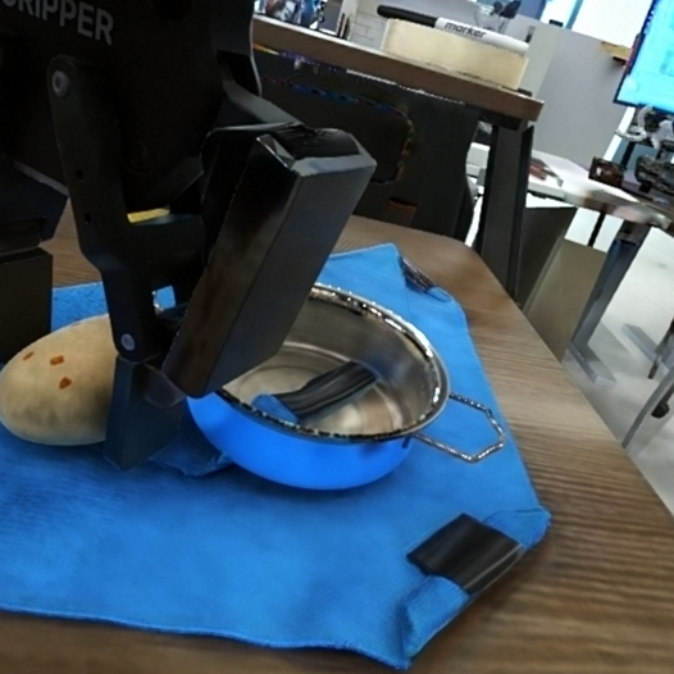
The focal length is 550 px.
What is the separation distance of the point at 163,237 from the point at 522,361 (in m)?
0.24

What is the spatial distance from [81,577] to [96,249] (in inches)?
3.39

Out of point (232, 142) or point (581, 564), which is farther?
point (581, 564)

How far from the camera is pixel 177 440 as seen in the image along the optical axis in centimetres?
18.9

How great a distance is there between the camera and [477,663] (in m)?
0.16

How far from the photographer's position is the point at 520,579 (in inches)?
7.34

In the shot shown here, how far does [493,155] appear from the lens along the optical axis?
0.48m

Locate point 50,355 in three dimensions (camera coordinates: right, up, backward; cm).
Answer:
(-8.1, -0.5, -16.0)

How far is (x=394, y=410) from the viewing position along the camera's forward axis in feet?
0.76

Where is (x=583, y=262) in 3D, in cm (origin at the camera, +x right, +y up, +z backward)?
(76.0, 23.4, -167.6)

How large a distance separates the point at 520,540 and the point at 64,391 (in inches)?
5.94

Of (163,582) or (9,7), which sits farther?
(163,582)

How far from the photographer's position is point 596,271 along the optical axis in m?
1.69

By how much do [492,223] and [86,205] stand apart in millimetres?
413

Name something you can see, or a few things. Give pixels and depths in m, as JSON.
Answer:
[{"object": "blue pot", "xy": [355, 322], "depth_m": 0.246}, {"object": "cream tape roll", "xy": [461, 50], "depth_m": 0.379}]

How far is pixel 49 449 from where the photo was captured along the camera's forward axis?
0.17 metres

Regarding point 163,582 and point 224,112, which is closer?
point 224,112

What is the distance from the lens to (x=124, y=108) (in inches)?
4.41
